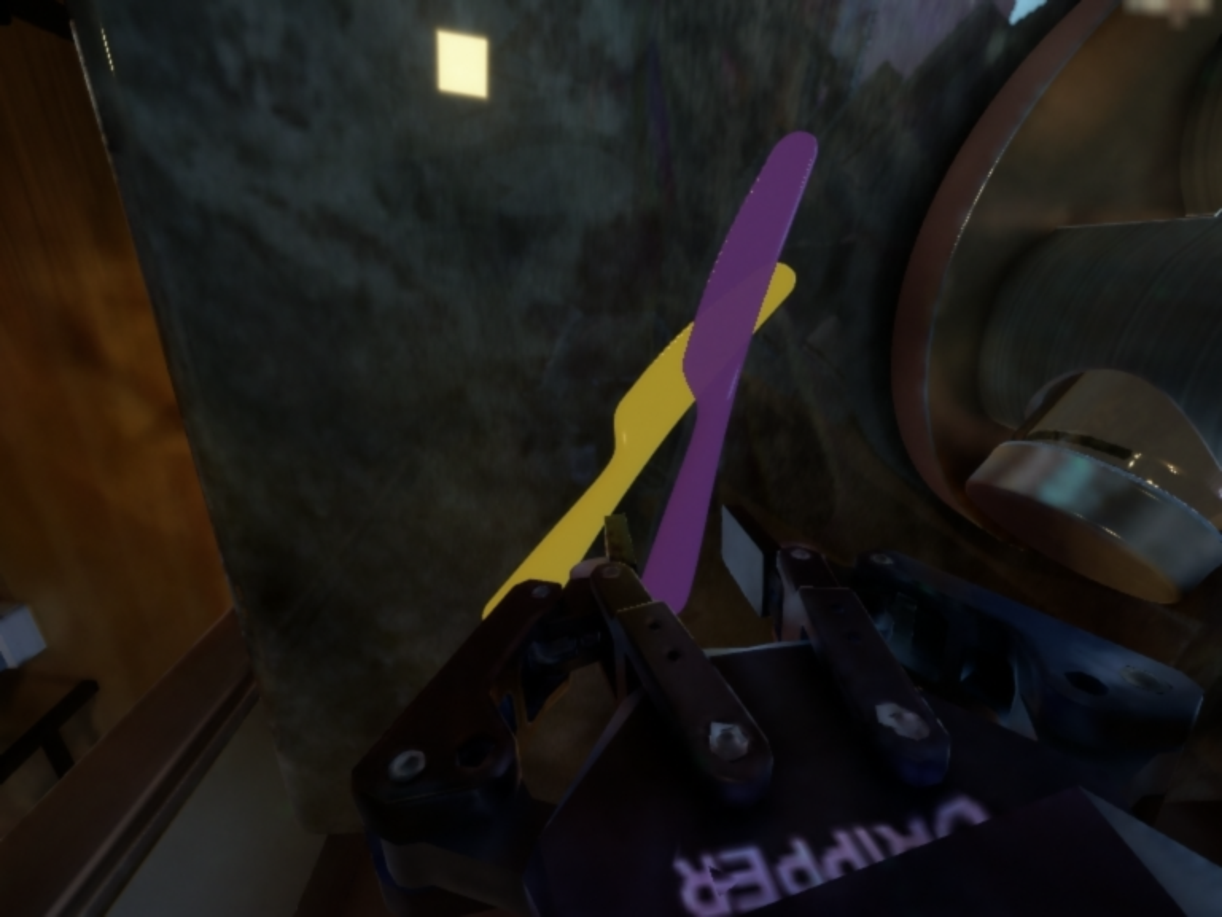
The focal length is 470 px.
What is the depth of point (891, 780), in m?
0.07
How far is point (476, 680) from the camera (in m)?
0.09
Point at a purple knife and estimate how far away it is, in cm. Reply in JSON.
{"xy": [785, 187], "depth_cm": 13.3}
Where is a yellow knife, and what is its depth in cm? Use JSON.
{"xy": [654, 401], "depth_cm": 16.1}
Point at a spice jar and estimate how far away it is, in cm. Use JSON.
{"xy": [1119, 448], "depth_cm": 9.8}
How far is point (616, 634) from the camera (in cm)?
9.9
